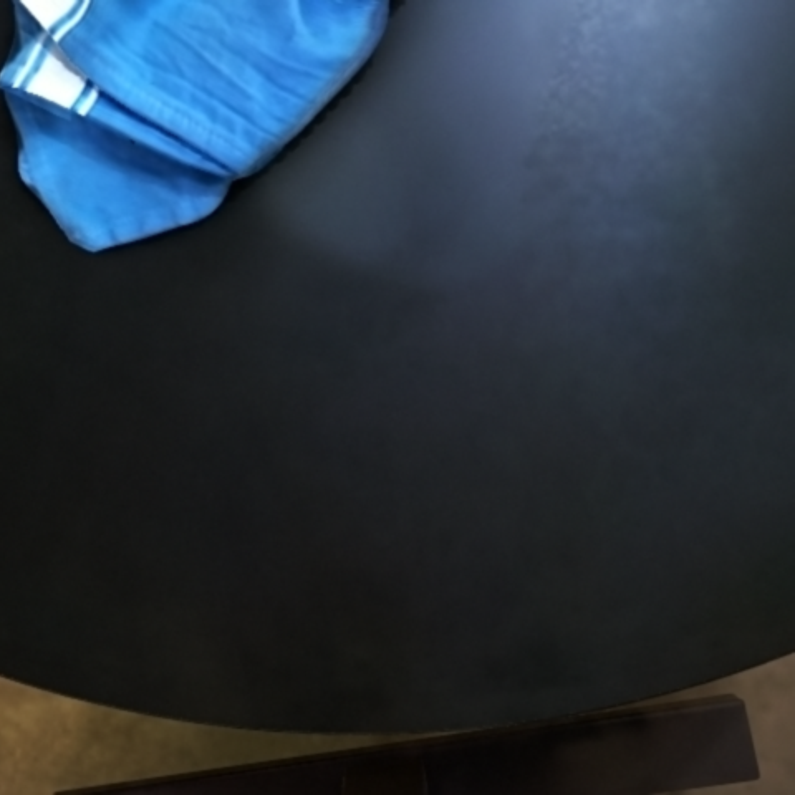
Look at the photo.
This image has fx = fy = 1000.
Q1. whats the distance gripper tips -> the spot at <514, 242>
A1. 0.399 m

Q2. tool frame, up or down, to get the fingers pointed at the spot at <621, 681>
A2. down

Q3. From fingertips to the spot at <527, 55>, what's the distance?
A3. 0.434 m

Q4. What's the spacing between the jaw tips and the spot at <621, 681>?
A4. 0.403 m

